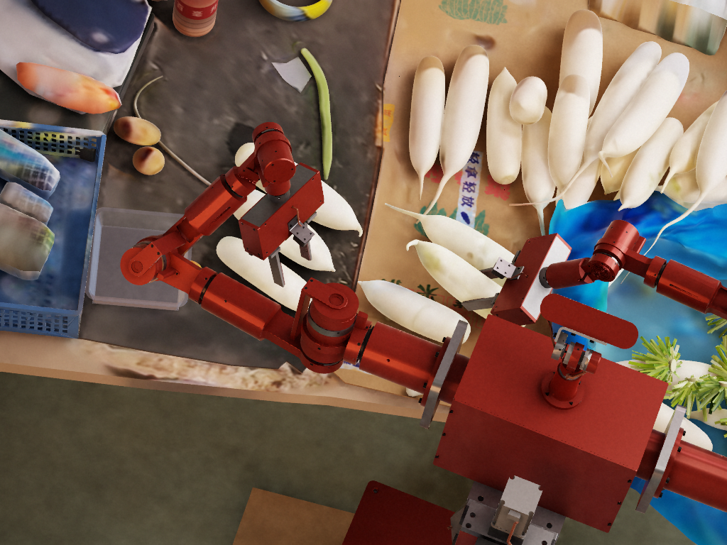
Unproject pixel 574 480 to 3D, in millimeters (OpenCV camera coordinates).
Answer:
(329, 325, 4071)

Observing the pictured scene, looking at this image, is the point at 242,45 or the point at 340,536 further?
the point at 340,536

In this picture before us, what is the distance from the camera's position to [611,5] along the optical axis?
490.3cm

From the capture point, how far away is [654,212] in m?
4.57

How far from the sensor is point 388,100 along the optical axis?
4741 mm

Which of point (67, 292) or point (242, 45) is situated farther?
point (242, 45)

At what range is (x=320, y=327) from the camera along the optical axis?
4086 mm

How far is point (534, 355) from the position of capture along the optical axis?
4.06 metres

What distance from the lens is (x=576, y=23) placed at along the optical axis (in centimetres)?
473.7

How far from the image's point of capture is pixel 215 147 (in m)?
4.65

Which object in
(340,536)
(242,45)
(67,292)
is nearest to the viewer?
(67,292)

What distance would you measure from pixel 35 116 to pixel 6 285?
1.082ft

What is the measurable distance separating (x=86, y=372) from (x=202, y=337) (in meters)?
0.21

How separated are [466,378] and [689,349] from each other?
656 mm

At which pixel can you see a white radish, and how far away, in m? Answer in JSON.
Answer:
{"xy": [465, 133], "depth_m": 4.648}

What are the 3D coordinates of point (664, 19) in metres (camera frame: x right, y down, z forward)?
(0.566, -0.477, 4.899)

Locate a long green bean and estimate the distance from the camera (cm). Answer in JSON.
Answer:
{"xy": [327, 140], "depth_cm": 467.7}

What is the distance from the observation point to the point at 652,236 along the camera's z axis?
178.93 inches

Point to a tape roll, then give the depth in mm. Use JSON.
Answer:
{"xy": [284, 10], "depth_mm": 4787}

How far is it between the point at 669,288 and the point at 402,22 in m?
0.89
